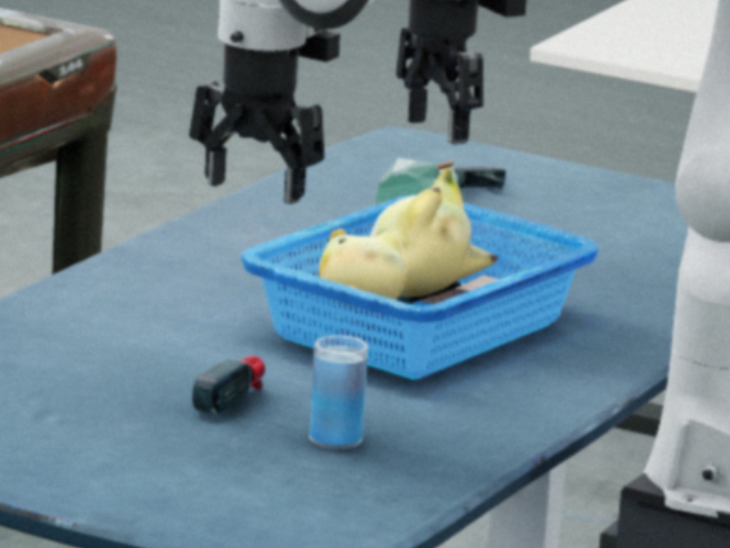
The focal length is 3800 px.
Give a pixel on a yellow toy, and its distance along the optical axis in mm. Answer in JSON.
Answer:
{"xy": [412, 229], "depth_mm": 4156}

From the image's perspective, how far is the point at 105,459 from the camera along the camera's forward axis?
3796mm

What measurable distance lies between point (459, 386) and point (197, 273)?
0.440 metres

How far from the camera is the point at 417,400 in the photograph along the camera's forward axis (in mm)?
4009

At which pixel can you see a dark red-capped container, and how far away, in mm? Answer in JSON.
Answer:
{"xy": [238, 380], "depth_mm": 3945}

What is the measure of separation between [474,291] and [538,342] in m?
0.176

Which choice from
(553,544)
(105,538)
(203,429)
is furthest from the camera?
(553,544)

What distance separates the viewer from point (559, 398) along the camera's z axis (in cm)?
403.9

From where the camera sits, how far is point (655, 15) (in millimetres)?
5897

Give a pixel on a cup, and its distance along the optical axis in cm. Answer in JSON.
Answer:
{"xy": [341, 383], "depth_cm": 383.4}

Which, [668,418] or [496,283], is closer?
[668,418]

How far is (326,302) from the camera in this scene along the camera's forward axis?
160.79 inches

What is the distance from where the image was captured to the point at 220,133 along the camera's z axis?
12.655 ft

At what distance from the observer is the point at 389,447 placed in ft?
12.712

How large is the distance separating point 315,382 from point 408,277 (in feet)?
1.097

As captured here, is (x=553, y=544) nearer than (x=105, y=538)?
No

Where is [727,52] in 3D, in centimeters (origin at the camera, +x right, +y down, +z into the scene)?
(34.8, -21.3, 364.3)

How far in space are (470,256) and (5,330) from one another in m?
0.521

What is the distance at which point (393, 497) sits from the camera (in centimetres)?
374.6

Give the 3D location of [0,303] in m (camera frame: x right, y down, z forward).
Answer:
(-0.404, 0.033, 4.222)
